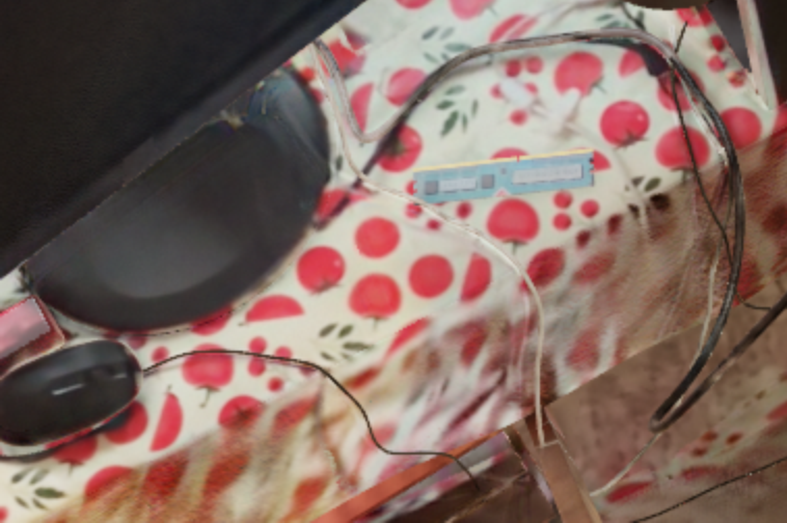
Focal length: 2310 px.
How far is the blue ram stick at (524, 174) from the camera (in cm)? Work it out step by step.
Physical size ≈ 13.3 cm
Opposite edges: (413, 187), (593, 167)
Apparent size = √((593 - 413)² + (187 - 167)²) = 181 px
Distance from the camera = focal length · physical size / apparent size = 2310 · 13.3 / 181 = 169.7 cm
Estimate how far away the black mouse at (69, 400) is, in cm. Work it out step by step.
Physical size ≈ 6.1 cm
Opposite edges: (50, 353), (82, 431)
Apparent size = √((82 - 50)² + (431 - 353)²) = 84 px
Distance from the camera = focal length · physical size / apparent size = 2310 · 6.1 / 84 = 167.8 cm
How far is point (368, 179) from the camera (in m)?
1.65
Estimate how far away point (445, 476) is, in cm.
195.7
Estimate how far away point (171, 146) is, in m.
1.51
